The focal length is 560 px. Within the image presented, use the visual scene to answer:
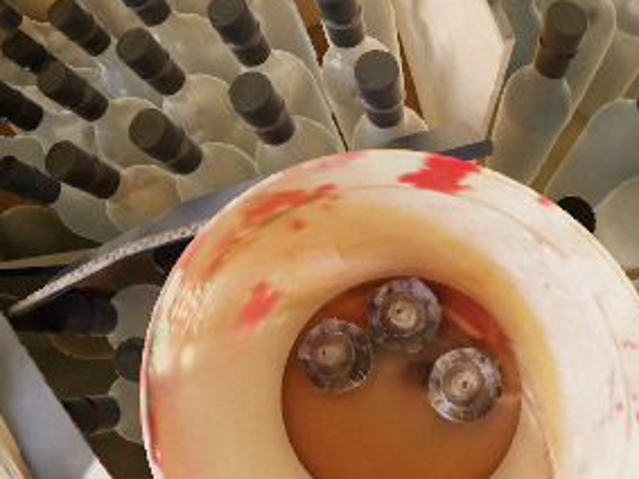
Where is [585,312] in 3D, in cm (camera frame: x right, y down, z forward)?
(9.8, 2.4, 18.7)

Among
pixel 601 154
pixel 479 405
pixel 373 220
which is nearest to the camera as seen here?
pixel 373 220

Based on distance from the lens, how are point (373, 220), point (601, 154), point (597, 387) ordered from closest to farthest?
point (597, 387) < point (373, 220) < point (601, 154)

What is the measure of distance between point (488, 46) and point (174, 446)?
25.4cm

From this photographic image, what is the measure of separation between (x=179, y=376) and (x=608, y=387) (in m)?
0.161

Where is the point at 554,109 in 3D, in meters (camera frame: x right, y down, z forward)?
(0.205, -0.115, 0.451)

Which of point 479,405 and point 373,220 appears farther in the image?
point 479,405

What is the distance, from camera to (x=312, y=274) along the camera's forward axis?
268 mm

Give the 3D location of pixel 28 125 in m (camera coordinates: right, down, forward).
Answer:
(-0.270, -0.114, 0.469)

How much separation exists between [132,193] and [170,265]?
0.145 meters

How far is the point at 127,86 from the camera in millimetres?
546

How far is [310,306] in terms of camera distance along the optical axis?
30.0 cm

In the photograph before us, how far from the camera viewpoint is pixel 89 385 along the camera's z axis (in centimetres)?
57.8

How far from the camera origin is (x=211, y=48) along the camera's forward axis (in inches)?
20.62

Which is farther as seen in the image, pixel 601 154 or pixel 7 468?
pixel 601 154

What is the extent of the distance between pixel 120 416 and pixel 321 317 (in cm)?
22.6

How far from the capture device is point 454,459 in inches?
11.08

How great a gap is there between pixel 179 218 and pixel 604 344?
0.847 feet

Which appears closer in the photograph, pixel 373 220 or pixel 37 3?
pixel 373 220

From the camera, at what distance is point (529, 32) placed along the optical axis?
1.455ft

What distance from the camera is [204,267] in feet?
0.641

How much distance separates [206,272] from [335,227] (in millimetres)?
59

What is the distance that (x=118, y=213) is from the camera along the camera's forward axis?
0.484 m
